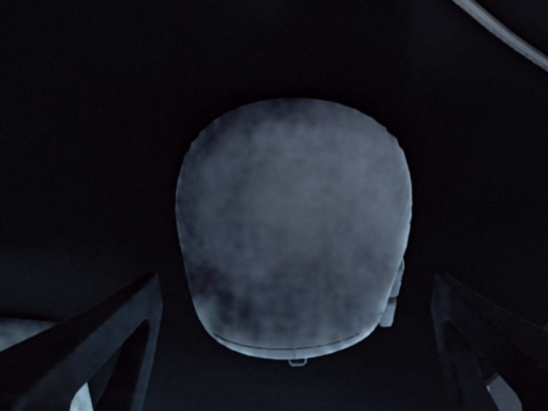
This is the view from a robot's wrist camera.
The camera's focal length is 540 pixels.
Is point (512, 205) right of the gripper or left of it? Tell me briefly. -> Right, I think.
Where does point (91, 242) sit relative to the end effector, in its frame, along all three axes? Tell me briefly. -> I'd say 67 millimeters left, 8 millimeters up and 14 millimeters forward.
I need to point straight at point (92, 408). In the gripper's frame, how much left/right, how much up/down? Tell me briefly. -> It's 112 millimeters left and 140 millimeters down.
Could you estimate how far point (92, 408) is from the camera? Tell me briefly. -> It's roughly 294 millimeters from the lens.
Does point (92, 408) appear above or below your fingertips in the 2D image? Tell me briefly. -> Point (92, 408) appears below the fingertips in the 2D image.
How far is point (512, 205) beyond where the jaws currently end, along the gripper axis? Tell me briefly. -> About 8 millimeters.
